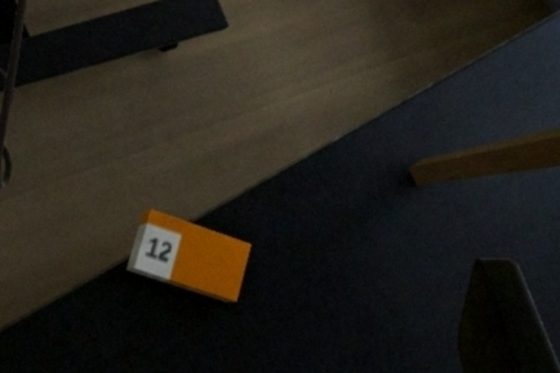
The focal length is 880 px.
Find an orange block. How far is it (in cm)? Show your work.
Position in the image: (203, 269)
Opposite edges: (135, 238), (243, 273)
Size in pixels = √((243 − 135)² + (273 − 238)²) = 114 px
True size ≈ 9.8 cm
Distance from the camera = focal length × true size / size in pixels = 880 × 9.8 / 114 = 75.6 cm
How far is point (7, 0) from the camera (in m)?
1.069
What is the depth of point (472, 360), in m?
0.145
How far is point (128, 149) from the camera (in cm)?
118.6
